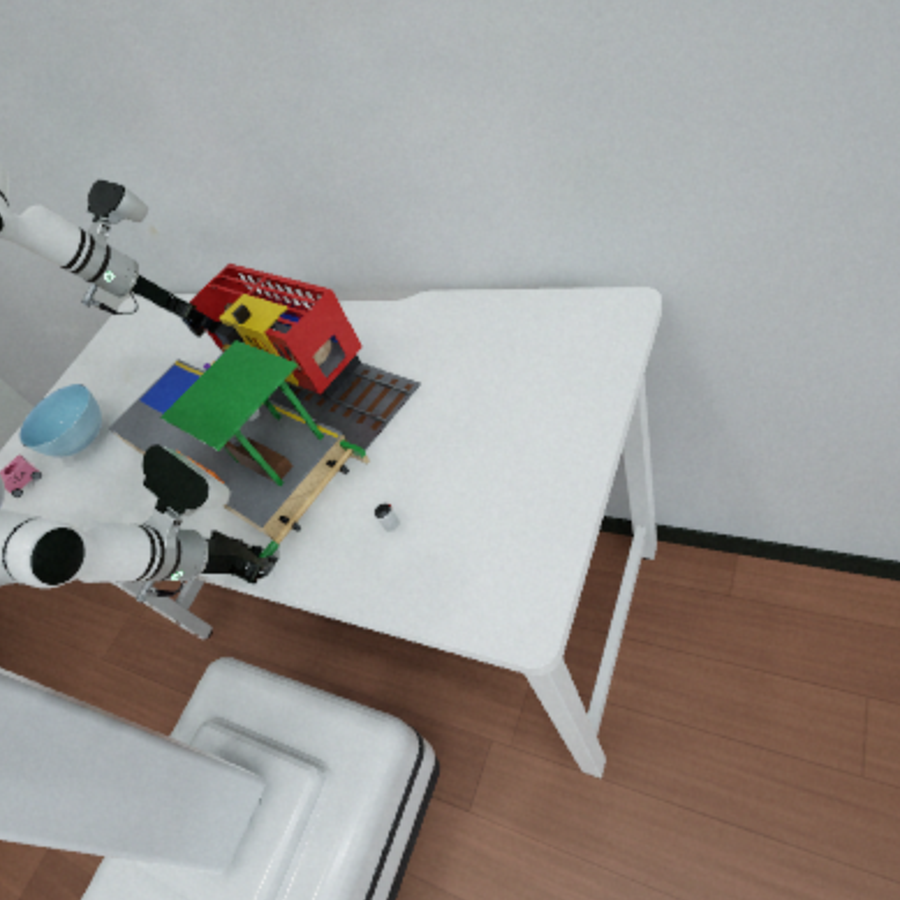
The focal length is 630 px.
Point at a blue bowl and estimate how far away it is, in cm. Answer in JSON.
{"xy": [72, 419], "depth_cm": 122.8}
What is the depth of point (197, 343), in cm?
126.7
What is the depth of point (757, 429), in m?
1.09
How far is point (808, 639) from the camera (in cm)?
127.5
